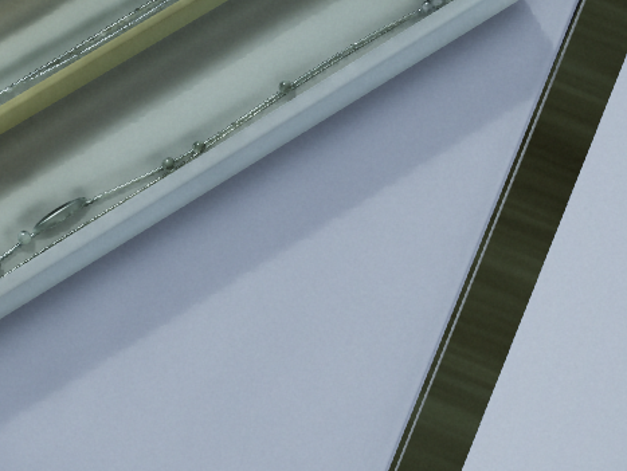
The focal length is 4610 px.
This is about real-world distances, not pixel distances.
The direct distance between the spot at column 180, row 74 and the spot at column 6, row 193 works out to 0.2 ft.
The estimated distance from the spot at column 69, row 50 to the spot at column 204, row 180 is 0.2 ft.
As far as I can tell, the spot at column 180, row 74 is 4.7 ft from the camera.
